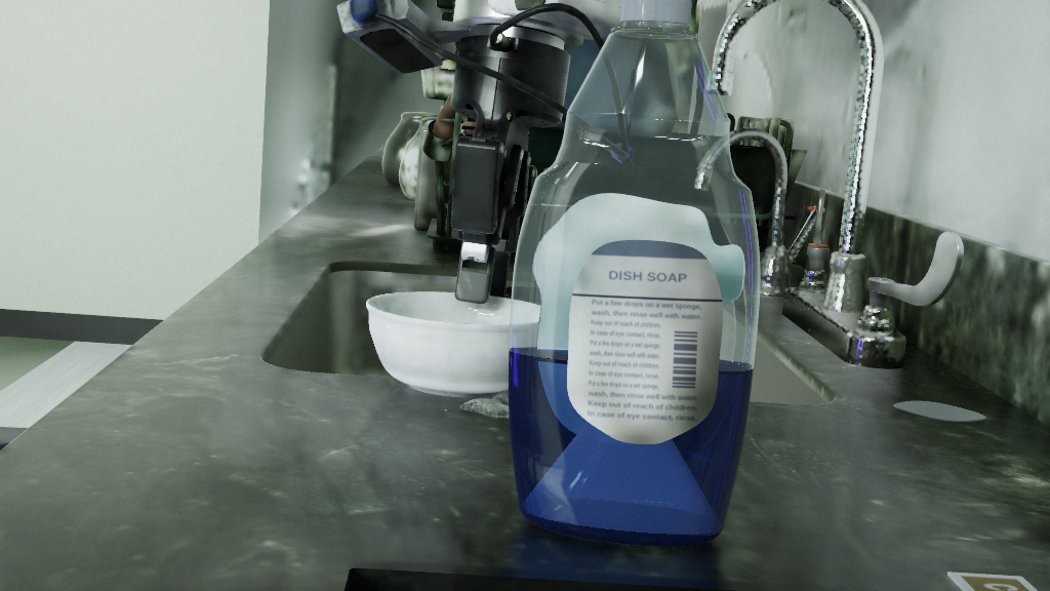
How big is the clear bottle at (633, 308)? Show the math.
Actual size ≈ 21.9 cm
Endpoints: (616, 543), (656, 21)
Size in pixels = sqrt((656 - 616)^2 + (543 - 21)^2) = 524 px
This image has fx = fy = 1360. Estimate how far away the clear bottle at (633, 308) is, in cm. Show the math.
Depth = focal length * actual size / size in pixels = 1360 * 21.9 / 524 = 56.8 cm
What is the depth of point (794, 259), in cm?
137.6
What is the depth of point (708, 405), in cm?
57.5
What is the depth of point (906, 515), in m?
0.659
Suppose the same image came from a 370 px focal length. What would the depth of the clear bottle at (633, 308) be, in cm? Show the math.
Depth = focal length * actual size / size in pixels = 370 * 21.9 / 524 = 15.5 cm
